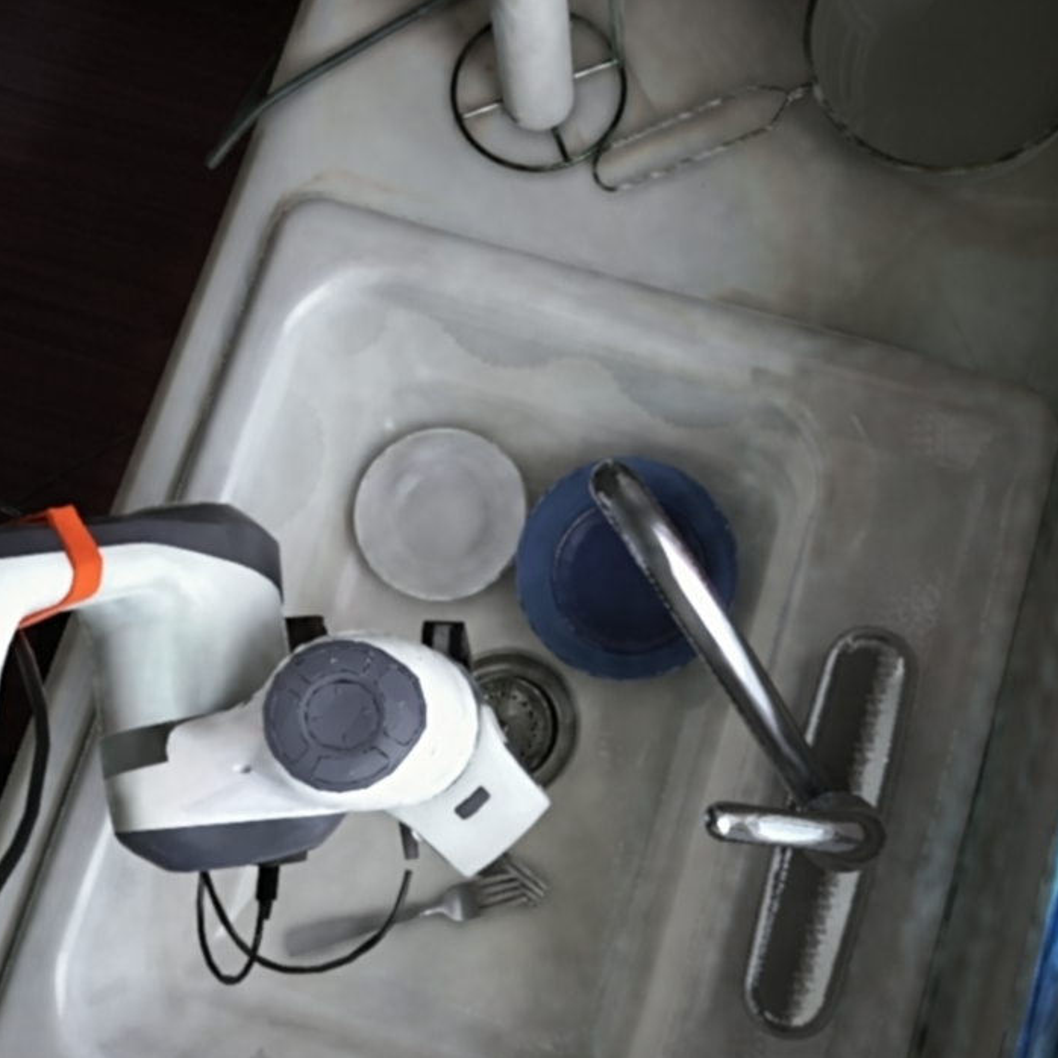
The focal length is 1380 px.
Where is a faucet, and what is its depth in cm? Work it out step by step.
Position in the image: (790, 926)
Endpoints: (751, 929), (851, 954)
Span in the image = √((851 - 751)² + (954 - 929)²) = 103 px
Real span ≈ 6.2 cm
Distance from the camera = focal length × real span / span in the image = 1380 × 6.2 / 103 = 83.1 cm
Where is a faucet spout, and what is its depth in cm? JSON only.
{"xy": [708, 623], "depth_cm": 76.3}
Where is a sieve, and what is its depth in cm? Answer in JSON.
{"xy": [999, 52], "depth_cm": 94.7}
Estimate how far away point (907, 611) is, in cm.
88.9
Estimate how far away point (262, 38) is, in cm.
199.5
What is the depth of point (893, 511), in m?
0.902
